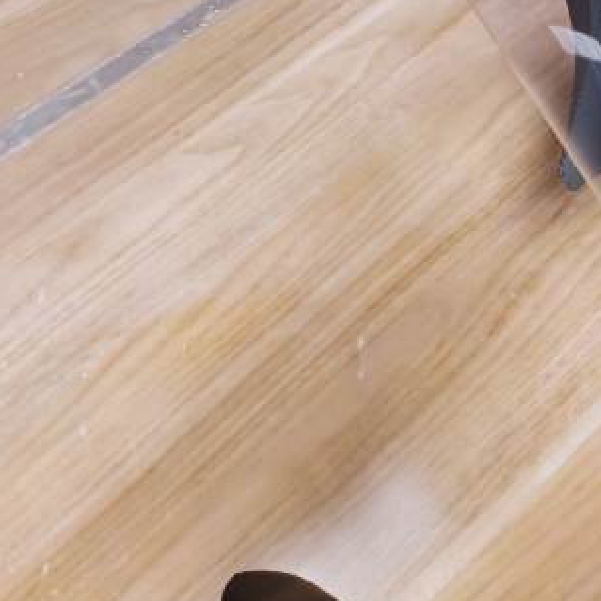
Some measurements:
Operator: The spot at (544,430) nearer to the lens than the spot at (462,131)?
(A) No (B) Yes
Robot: (B) Yes
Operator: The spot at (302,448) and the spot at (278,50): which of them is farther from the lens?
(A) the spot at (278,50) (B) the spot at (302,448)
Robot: (A) the spot at (278,50)
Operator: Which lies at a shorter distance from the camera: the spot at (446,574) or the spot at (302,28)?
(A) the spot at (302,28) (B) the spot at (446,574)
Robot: (B) the spot at (446,574)
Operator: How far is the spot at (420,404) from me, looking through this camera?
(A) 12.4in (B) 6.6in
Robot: (A) 12.4in
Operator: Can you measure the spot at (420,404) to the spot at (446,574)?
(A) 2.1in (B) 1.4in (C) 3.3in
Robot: (C) 3.3in
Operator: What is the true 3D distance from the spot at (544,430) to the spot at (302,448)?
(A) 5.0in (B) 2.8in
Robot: (A) 5.0in
